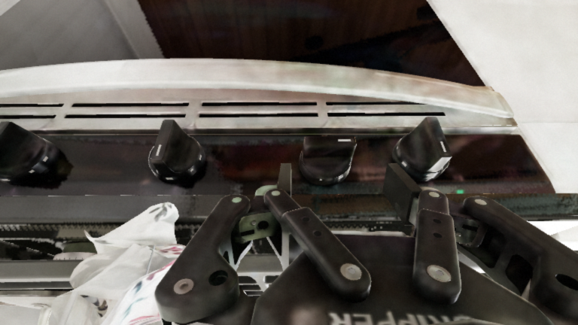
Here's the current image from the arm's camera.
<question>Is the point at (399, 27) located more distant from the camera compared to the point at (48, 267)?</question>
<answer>yes</answer>
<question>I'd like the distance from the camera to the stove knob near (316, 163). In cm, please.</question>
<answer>23.6 cm</answer>
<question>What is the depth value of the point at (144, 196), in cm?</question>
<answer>22.5 cm</answer>
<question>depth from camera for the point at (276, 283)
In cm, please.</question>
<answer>7.7 cm</answer>
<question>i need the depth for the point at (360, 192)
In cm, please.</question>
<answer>24.3 cm</answer>
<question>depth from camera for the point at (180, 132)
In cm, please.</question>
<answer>24.3 cm</answer>
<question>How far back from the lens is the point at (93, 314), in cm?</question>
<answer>18.6 cm</answer>
